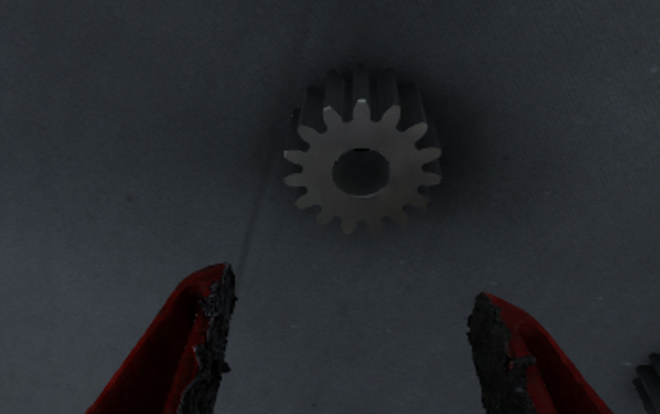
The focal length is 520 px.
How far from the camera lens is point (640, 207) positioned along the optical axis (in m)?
0.174

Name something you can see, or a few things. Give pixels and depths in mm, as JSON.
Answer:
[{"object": "metal gear", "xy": [414, 166], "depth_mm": 138}]

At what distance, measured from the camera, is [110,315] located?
0.216 metres

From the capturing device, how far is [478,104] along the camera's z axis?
155mm

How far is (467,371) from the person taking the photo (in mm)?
226

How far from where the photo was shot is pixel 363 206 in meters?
0.146

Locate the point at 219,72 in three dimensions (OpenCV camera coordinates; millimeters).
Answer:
(-33, -40, 151)

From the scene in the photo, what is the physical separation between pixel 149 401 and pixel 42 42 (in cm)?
12.0

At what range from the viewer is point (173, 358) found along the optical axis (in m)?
0.084

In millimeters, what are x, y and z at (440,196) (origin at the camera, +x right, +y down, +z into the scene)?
(35, -4, 174)

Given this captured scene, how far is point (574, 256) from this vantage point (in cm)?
18.7

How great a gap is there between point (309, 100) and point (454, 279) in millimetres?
91

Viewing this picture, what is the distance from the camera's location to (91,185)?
0.579 feet

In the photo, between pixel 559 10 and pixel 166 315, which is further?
pixel 559 10

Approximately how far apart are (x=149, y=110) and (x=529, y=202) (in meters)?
0.124

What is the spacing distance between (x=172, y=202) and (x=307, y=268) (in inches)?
2.16
